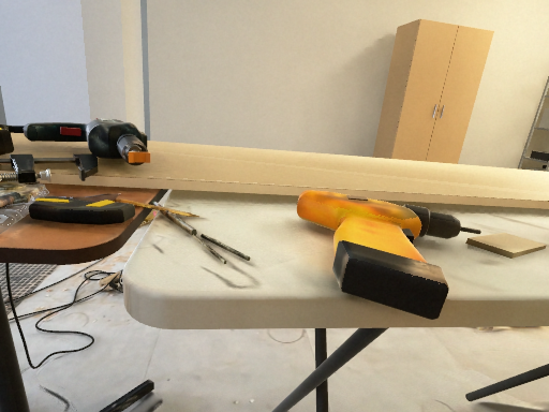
Estimate depth: the yellow cordless drill at (404, 279). Answer in a sentence.
I'd estimate 282 millimetres.
depth from camera for the bar clamp at (17, 161)
Answer in a sentence.
It's roughly 485 millimetres from the lens.
Is the small beige block at (517, 244) less than 220 millimetres from the camera?
no
